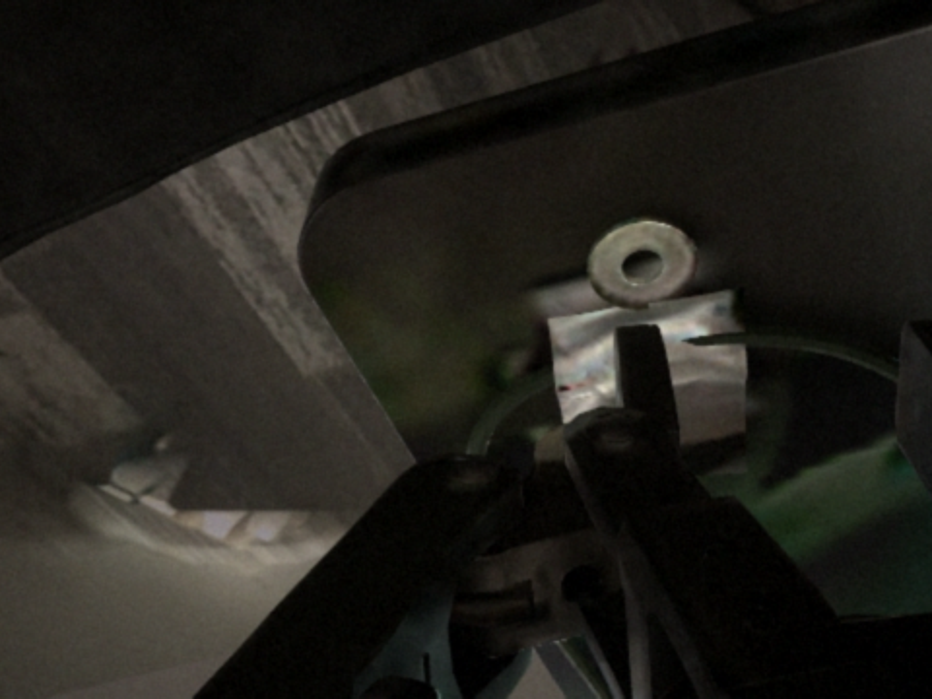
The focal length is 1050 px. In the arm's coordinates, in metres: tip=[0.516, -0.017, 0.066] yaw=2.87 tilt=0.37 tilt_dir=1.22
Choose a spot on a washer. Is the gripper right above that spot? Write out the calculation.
Washer: at (676, 268)
Where the gripper would land: (743, 238)
Offset right in the picture ≈ -0.012 m
Offset up in the picture ≈ -0.004 m
Picture right, in the arm's axes = (cos(yaw), sin(yaw)) = (cos(2.87), sin(2.87)) = (-0.963, 0.268)
Picture up, in the arm's axes = (-sin(yaw), cos(yaw)) = (-0.268, -0.963)
Move = offset right × picture right + offset up × picture up = -0.012 × (-0.963, 0.268) + (-0.004) × (-0.268, -0.963) = (0.013, 0.001) m
Goal = tip + move = (0.516, -0.017) + (0.013, 0.001) = (0.529, -0.016) m
Length of the move = √(0.013² + 0.001²) = 0.013 m
Lined up (within 0.02 m)? 0.013 < 0.02, so yes
